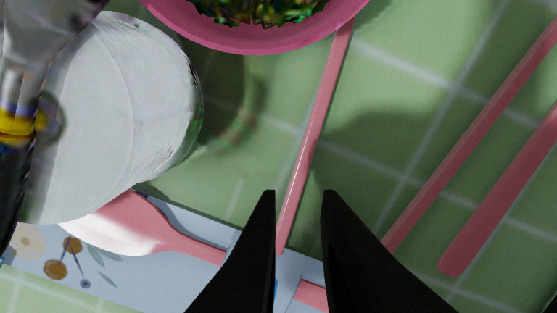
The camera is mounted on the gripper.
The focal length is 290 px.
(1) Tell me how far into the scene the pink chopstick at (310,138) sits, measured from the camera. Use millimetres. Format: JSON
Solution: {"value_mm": 119}
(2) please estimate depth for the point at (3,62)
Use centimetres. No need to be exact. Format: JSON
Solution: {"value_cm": 6}
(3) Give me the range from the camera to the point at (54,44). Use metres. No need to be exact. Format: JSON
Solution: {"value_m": 0.06}
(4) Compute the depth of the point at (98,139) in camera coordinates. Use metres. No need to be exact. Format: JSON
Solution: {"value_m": 0.07}
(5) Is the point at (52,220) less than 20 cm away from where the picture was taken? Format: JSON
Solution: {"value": true}
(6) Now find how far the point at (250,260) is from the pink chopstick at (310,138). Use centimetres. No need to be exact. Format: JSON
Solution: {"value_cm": 7}
